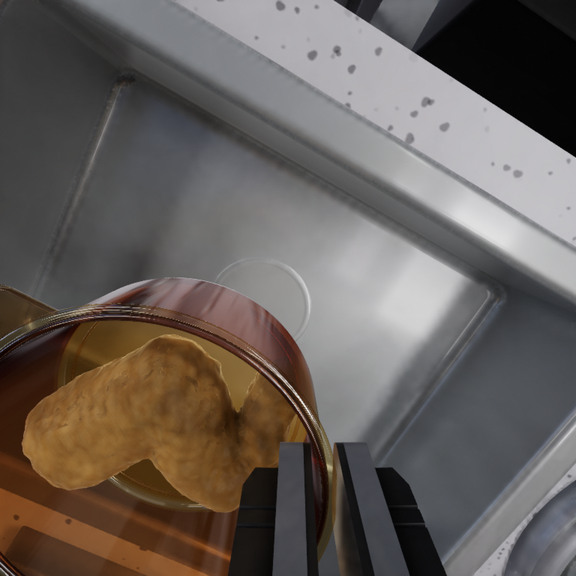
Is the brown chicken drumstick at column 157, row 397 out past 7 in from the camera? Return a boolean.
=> false
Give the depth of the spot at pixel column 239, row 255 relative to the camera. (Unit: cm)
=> Roughly 20.8 cm from the viewpoint.
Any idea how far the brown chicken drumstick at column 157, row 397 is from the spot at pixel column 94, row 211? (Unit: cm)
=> 13.8 cm or so.
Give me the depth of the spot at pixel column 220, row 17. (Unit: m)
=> The camera is 0.118 m from the spot at pixel column 220, row 17.
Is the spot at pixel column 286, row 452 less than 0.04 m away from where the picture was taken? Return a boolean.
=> false
